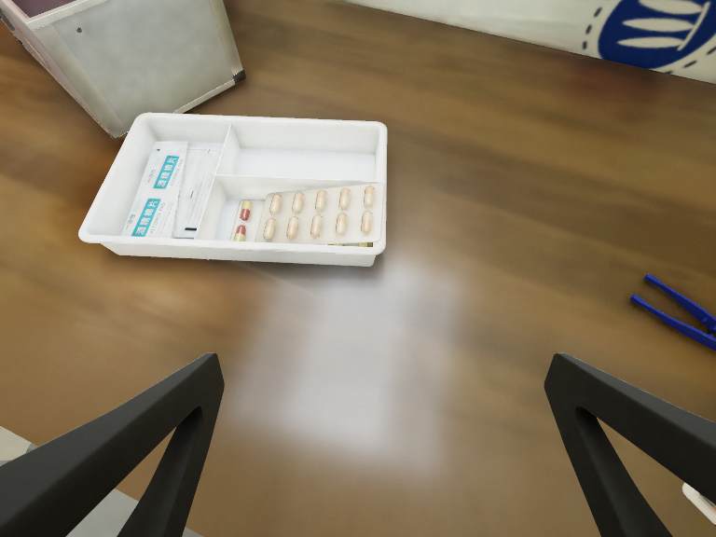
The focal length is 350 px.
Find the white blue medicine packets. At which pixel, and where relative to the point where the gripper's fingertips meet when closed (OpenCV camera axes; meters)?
[157, 210], offset (-0.185, -0.082, 0.200)

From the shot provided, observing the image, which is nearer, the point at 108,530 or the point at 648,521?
the point at 648,521

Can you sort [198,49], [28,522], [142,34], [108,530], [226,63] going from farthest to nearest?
[108,530], [226,63], [198,49], [142,34], [28,522]

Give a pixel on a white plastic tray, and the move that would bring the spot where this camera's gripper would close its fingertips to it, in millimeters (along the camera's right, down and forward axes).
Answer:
(338,147), offset (-27, -152, 243)

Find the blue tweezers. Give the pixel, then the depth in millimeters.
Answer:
(697, 335), 262 millimeters

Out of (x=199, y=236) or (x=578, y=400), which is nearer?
(x=578, y=400)

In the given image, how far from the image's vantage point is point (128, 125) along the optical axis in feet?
1.134

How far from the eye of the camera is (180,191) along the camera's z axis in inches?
12.52

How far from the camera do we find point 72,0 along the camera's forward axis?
0.441 metres

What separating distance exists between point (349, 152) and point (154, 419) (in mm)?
320

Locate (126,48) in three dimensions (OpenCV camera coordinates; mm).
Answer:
(-204, -193, 305)

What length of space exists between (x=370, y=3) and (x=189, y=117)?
1.085ft

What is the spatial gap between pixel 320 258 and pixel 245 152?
0.154 meters

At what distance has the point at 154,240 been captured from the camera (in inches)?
10.41

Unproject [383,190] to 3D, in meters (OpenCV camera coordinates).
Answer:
(0.021, -0.064, 0.286)

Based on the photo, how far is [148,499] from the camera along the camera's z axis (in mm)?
81

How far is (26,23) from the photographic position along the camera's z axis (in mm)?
251

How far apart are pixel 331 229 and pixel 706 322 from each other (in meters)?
0.303

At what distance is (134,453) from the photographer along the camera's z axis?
0.066 m

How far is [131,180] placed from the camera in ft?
1.034
